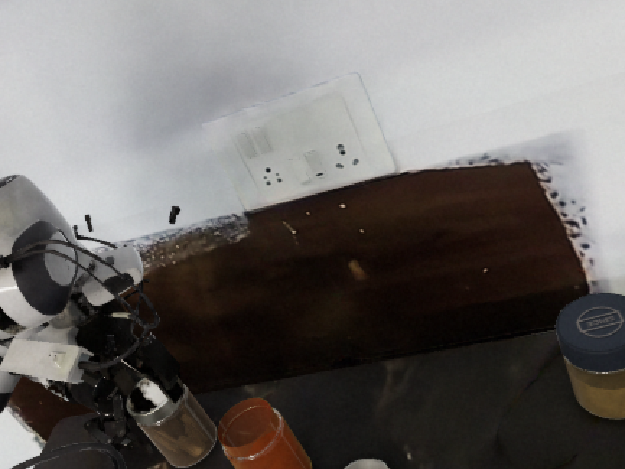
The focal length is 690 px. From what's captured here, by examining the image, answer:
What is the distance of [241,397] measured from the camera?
1.003m

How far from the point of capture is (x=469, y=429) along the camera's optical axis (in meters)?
0.805

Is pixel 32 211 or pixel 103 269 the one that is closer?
pixel 32 211

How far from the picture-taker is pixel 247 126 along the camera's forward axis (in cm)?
93.7

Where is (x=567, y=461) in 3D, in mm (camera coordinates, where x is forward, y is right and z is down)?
(726, 267, 238)

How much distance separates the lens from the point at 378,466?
0.801m

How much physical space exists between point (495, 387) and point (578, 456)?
0.134 m

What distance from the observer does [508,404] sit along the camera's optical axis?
0.811 m

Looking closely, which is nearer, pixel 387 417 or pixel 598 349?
pixel 598 349

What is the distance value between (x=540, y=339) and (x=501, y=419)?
0.417 ft

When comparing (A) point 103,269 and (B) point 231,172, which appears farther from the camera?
(B) point 231,172

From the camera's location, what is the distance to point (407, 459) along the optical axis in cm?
80.5

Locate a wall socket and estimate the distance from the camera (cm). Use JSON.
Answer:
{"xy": [266, 156], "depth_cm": 96.2}

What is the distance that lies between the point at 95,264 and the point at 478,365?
0.487 meters

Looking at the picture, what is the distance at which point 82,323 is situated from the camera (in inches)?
31.13

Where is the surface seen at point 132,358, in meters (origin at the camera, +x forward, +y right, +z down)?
(0.835, -0.222, 0.153)

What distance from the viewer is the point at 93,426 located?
3.101 ft

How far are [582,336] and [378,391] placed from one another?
0.953ft
